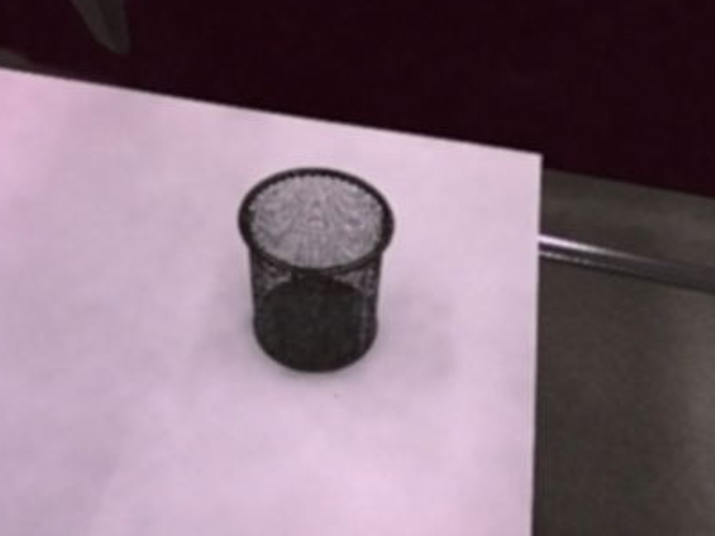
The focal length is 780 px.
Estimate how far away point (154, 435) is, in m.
0.473
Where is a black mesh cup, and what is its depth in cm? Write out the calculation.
Pixel: (319, 358)
Opposite edges: (316, 167), (316, 373)
Apparent size = 373 - 167 = 206 px
True size ≈ 13.0 cm
Distance = focal length · true size / apparent size = 780 · 13.0 / 206 = 49.2 cm
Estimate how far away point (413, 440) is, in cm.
49.3
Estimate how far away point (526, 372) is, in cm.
53.5
